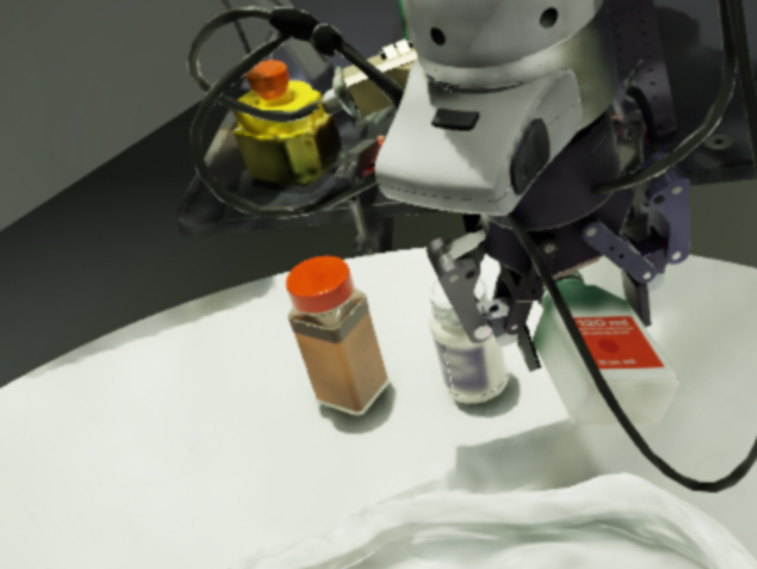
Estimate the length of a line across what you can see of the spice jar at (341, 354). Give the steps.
Actual size: about 5.5 cm
Endpoints: (303, 366), (380, 344)
Size in the image = sqrt((380 - 303)^2 + (366 - 344)^2) = 80 px
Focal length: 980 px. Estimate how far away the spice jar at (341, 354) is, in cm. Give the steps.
Distance = focal length * actual size / size in the image = 980 * 5.5 / 80 = 67.4 cm
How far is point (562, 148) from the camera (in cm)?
42.5
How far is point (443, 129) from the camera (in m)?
0.412
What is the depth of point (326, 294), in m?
0.631
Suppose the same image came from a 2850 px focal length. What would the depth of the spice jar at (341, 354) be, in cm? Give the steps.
Distance = focal length * actual size / size in the image = 2850 * 5.5 / 80 = 195.9 cm
